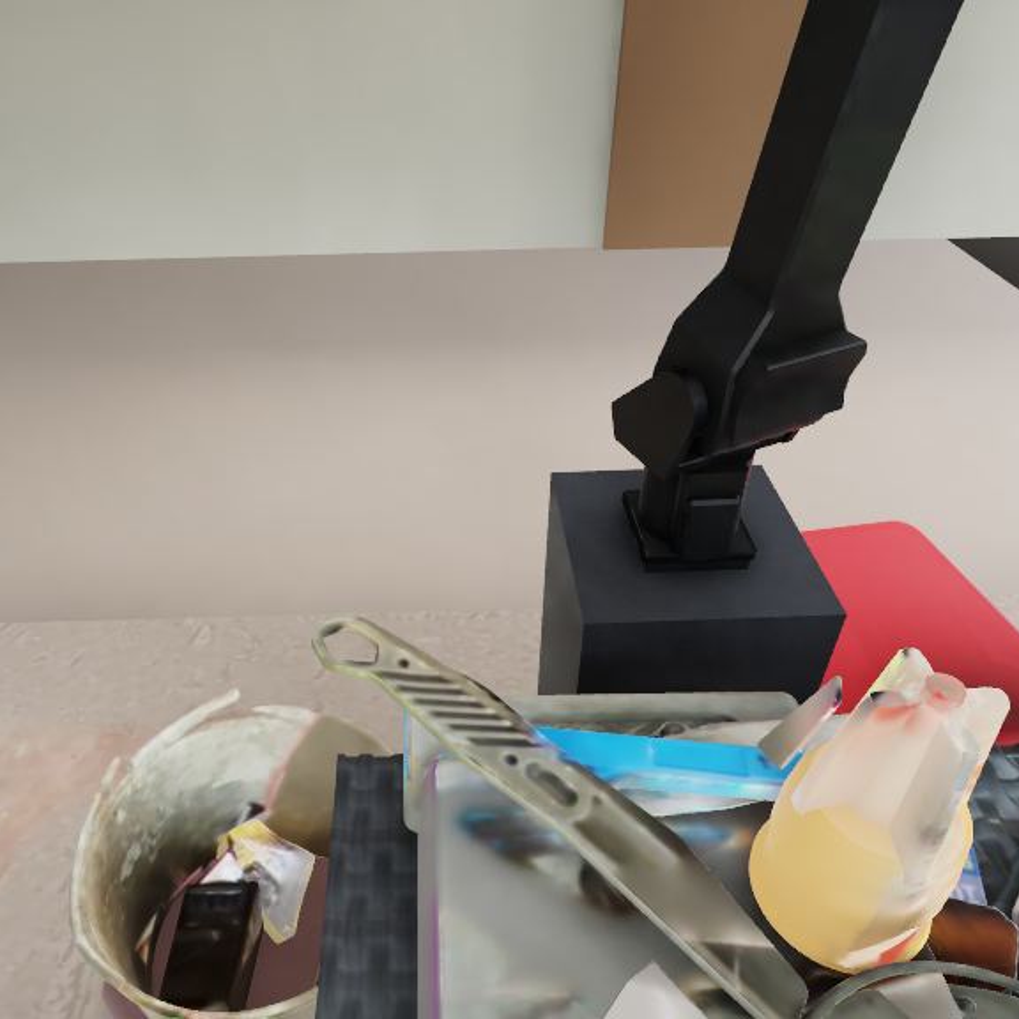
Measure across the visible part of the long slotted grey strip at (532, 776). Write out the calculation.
Real span ≈ 17.4 cm
Endpoints: (338, 619), (806, 999)
Span in pixels = √((806 − 338)² + (999 − 619)²) = 603 px
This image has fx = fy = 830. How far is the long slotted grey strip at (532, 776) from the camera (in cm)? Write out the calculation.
Depth = focal length × real span ÷ span in pixels = 830 × 17.4 ÷ 603 = 24.0 cm
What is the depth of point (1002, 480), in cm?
169.6
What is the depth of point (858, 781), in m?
0.213
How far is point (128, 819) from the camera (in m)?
0.829
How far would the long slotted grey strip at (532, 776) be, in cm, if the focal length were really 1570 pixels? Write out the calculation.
Depth = focal length × real span ÷ span in pixels = 1570 × 17.4 ÷ 603 = 45.3 cm
